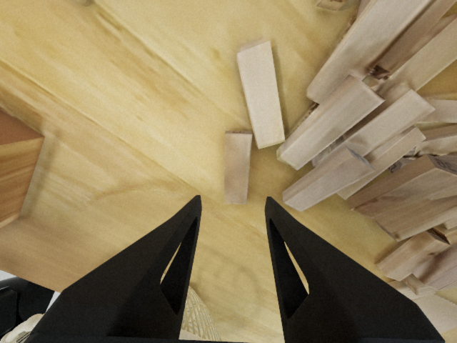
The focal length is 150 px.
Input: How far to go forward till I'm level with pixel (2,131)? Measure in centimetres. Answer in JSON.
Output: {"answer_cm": 3}
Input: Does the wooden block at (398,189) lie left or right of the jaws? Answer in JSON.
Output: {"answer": "right"}
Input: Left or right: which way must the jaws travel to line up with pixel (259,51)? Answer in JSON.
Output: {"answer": "right"}
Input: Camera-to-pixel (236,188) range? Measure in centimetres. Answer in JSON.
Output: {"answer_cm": 14}
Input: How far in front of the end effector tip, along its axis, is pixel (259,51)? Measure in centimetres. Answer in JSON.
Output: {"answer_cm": 4}
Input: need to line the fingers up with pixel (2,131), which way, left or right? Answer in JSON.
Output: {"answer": "left"}
